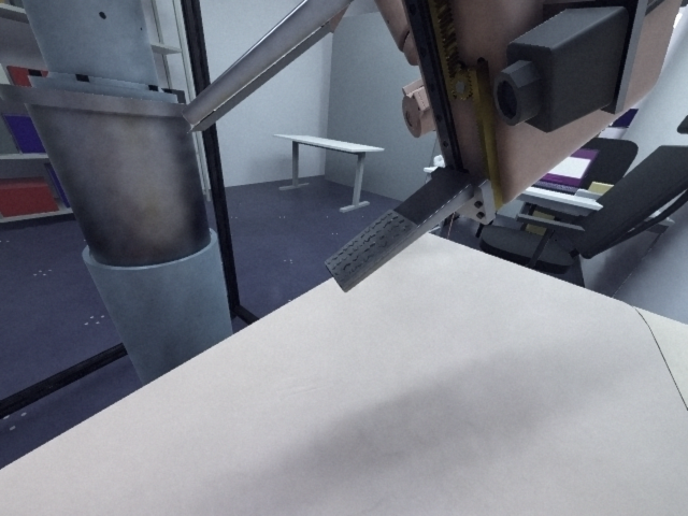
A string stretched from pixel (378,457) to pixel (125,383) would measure fifty inches.
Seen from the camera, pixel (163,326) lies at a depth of fifteen inches.
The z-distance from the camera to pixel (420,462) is seven inches.
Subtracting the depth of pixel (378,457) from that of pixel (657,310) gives thirty-three inches.
